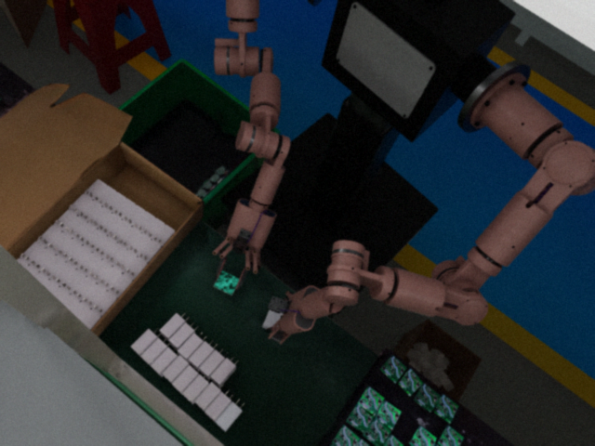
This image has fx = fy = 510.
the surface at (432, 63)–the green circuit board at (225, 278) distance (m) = 0.63
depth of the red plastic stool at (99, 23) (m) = 1.98
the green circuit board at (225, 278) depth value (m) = 1.17
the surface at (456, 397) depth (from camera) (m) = 1.69
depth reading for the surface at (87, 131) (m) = 1.24
